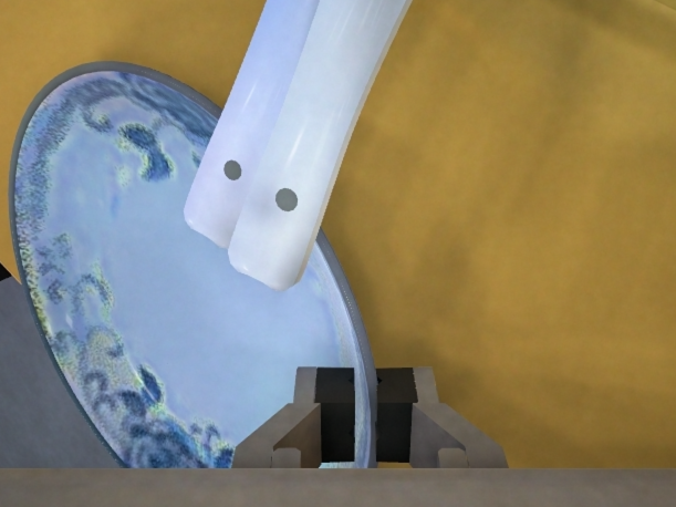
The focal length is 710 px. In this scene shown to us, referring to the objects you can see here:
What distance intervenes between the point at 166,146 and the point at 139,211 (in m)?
0.03

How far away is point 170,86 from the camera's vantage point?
178 millimetres

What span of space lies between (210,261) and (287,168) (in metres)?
0.11

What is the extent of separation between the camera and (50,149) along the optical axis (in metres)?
0.24

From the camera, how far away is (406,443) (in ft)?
0.55

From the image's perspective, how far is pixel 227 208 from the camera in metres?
0.15

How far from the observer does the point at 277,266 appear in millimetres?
133

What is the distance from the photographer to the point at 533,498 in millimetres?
123

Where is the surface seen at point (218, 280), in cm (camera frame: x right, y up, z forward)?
(-3.8, -0.9, 22.7)

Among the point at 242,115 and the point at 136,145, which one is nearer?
the point at 242,115

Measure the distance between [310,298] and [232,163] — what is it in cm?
6.1

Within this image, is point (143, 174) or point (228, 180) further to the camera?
point (143, 174)

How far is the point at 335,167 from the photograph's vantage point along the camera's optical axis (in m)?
0.12

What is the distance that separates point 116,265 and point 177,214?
4.6 cm

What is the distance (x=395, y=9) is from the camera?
0.11 m

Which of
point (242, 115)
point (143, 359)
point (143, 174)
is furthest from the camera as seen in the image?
point (143, 359)

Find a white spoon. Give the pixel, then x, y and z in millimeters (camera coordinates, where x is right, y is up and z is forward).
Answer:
[281, 205], at (-10, 9, 128)

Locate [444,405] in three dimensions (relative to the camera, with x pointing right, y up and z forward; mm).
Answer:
(24, -35, 162)
